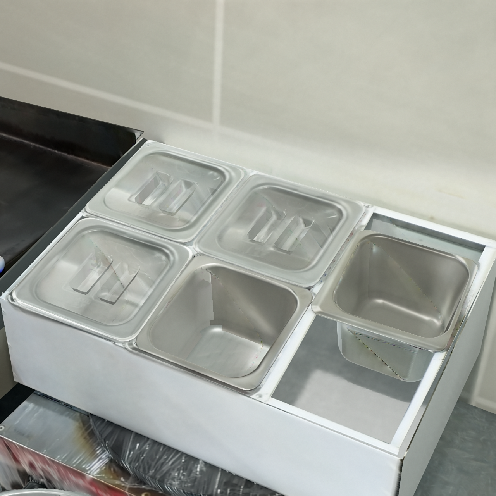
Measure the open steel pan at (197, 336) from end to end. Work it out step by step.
Real size ≈ 15.9 cm
Opposite edges: (164, 296), (285, 344)
Apparent size = √((285 - 164)² + (344 - 296)²) = 130 px
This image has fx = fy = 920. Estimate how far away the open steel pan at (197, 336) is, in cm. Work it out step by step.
Depth = focal length × real size / apparent size = 920 × 15.9 / 130 = 112.5 cm
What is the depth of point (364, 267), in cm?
119.3
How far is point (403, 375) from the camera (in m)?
1.108
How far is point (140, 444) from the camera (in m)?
1.093
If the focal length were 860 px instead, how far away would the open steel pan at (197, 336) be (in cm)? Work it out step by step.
Depth = focal length × real size / apparent size = 860 × 15.9 / 130 = 105.2 cm
